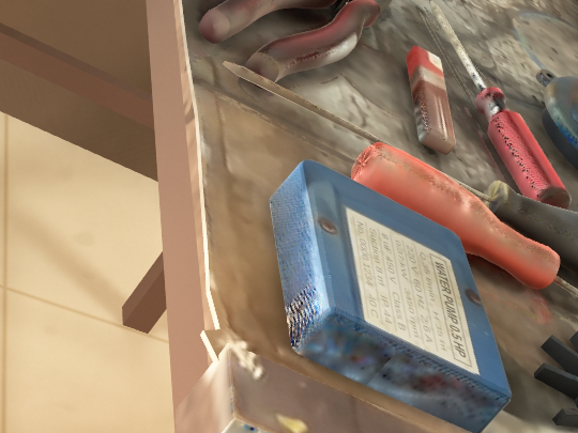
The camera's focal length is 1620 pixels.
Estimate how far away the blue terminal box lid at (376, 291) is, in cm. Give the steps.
Actual span: about 9.5 cm
Opposite edges: (275, 241), (499, 353)
Apparent span = sqrt((499 - 275)^2 + (353 - 241)^2) = 250 px
Depth = focal length * actual span / apparent span = 1620 * 9.5 / 250 = 61.6 cm
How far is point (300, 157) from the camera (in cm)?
70.0
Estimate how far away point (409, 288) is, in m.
0.615
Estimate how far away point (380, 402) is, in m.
0.589
